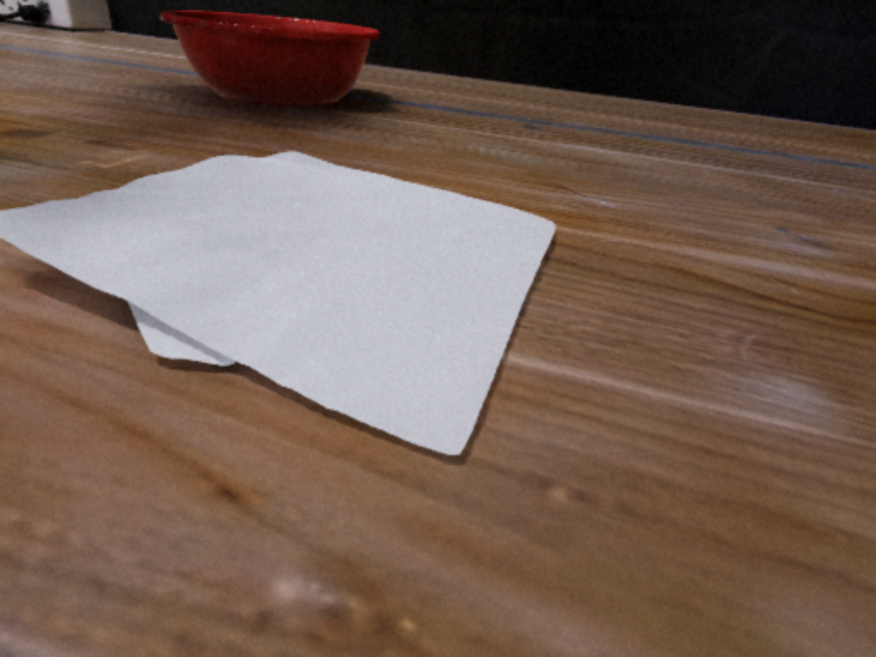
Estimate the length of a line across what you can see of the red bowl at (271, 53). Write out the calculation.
Real size ~ 13.0 cm
Edges: (185, 52), (362, 69)
Size in the image = sqrt((362 - 185)**2 + (69 - 52)**2) = 178 px
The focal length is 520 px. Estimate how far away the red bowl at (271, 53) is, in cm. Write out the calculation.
Distance from the camera = focal length * real size / size in the image = 520 * 13.0 / 178 = 38.0 cm
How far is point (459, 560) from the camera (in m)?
0.087
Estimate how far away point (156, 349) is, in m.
0.123
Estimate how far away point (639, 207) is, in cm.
26.3
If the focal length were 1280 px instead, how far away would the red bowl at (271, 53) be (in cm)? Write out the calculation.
Distance from the camera = focal length * real size / size in the image = 1280 * 13.0 / 178 = 93.5 cm
